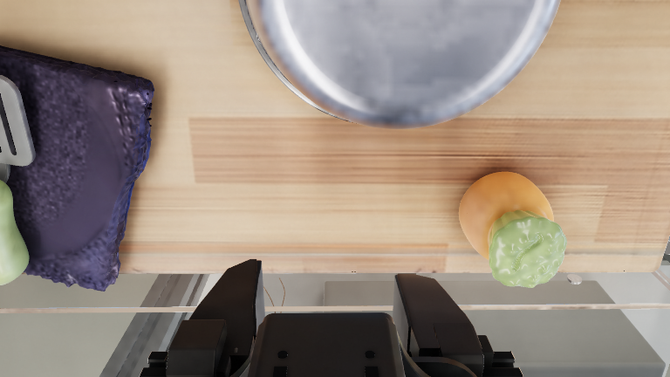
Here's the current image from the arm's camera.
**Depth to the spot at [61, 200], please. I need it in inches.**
Its depth is about 8.3 inches.

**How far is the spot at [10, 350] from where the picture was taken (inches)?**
Depth: 36.8 inches.

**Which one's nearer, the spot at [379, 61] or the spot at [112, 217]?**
The nearer one is the spot at [379, 61].

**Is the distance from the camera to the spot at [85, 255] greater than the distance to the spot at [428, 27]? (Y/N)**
Y

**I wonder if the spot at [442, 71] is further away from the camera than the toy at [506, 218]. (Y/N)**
N

